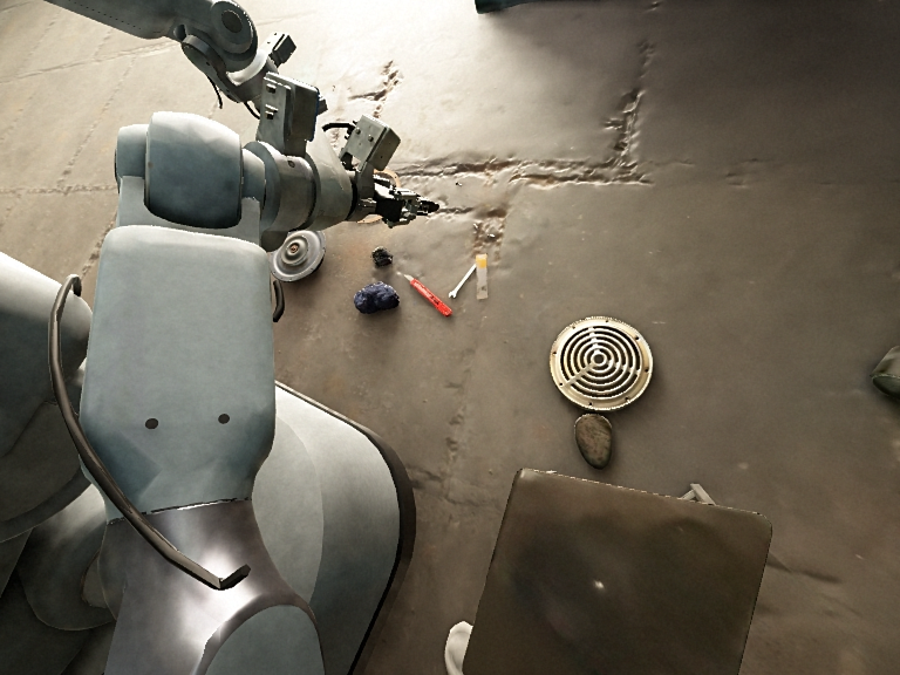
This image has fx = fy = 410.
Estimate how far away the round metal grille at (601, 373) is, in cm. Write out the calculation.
True size ≈ 14.9 cm
Opposite edges: (601, 316), (601, 412)
Size in pixels = 412 − 316 = 96 px
Depth = focal length × true size ÷ size in pixels = 410 × 14.9 ÷ 96 = 63.6 cm
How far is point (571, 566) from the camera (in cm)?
39.9
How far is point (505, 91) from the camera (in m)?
0.876
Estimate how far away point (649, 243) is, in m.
0.665
